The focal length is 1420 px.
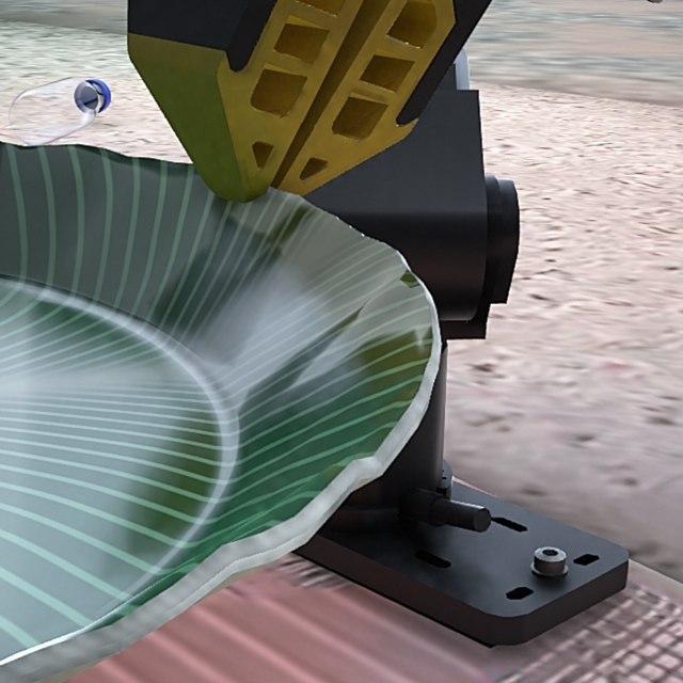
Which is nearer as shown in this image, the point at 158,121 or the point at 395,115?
the point at 395,115

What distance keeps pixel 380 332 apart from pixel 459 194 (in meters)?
0.220

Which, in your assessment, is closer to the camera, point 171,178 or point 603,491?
point 171,178

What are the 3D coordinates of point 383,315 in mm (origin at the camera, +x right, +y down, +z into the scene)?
(7, -4, 232)

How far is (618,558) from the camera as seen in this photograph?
0.468 metres

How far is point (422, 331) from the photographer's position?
0.215m

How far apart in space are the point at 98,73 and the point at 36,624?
172.8 centimetres

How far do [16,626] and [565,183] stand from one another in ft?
3.408

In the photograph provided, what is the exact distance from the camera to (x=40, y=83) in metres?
1.721

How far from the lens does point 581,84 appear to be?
1.790m

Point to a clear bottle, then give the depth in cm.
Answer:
(33, 124), 128.1 cm

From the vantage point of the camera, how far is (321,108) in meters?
0.296

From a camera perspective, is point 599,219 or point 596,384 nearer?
point 596,384

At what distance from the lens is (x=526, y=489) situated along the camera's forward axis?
56.2 centimetres

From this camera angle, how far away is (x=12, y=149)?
1.150 feet

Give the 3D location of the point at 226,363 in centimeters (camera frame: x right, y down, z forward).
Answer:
(-2.1, 0.4, 26.1)

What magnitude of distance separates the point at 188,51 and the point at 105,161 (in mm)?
62

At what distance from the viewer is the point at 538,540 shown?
48.1cm
